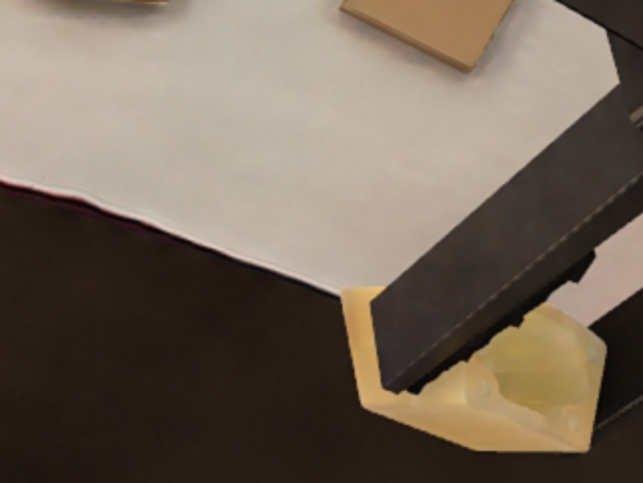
What's the camera's distance to pixel (115,185)?
a) 8.2 in
b) 18.1 in
c) 39.7 in
d) 87.1 in
=> b
pixel (147,91) further than 30 in from cam
a) No
b) Yes
=> a
What's the as-the-crow-flies distance from pixel (147,91) to pixel (115,185)?
a) 0.7 in
b) 1.2 in
=> b
Camera distance of pixel (249,91)?
a) 19.1 in
b) 12.9 in
=> a
I need the actual distance from pixel (277,265) to pixel (31,41), not the on-screen one.
a) 3.7 in
b) 1.9 in
c) 1.0 in
d) 0.5 in
=> a
Range to pixel (63,123)?
a) 84.6 in
b) 18.3 in
c) 39.4 in
d) 181.7 in
=> b
How far from the camera would you say pixel (277,265) is?
a) 12.6 in
b) 17.9 in
c) 36.1 in
d) 25.4 in
=> b
Please tell me the depth of pixel (423,61) as seen from the camera.
a) 19.4 in
b) 11.5 in
=> a
